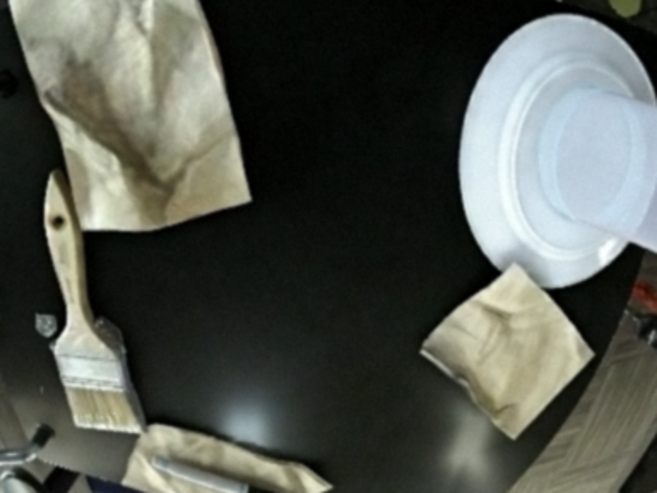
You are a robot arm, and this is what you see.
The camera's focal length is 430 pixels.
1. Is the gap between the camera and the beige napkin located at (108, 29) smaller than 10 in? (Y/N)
Y
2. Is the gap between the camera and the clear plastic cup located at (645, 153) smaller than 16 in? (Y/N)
Y
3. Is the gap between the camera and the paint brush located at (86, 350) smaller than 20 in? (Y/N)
Y
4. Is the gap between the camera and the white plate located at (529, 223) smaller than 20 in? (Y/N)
Y
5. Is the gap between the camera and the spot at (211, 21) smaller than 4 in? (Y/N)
N
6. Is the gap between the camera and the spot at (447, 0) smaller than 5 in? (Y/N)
N
